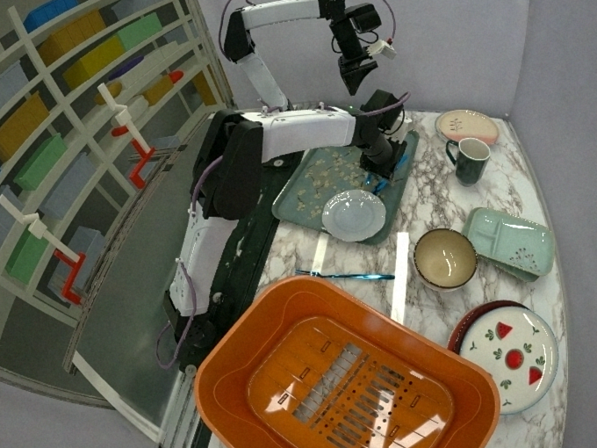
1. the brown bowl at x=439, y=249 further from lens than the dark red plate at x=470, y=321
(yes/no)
Yes
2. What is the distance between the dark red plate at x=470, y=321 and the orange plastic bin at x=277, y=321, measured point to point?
The orange plastic bin at x=277, y=321 lies at a distance from the dark red plate at x=470, y=321 of about 34.9 centimetres.
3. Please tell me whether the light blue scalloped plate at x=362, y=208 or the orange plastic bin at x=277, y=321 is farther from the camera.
Between the orange plastic bin at x=277, y=321 and the light blue scalloped plate at x=362, y=208, the one that lies farther from the camera is the light blue scalloped plate.
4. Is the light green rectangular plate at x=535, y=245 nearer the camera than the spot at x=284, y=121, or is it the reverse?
Of the light green rectangular plate at x=535, y=245 and the spot at x=284, y=121, the camera is closer to the spot at x=284, y=121.
